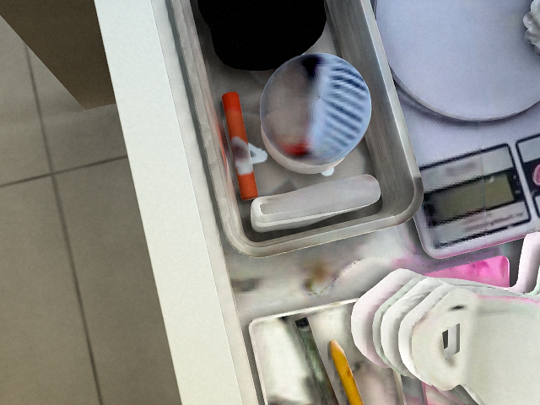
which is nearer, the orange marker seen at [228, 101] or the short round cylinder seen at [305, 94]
The short round cylinder
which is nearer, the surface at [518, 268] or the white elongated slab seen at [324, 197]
The white elongated slab seen at [324, 197]
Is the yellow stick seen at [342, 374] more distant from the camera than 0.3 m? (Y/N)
Y
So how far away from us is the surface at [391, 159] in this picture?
0.422 m
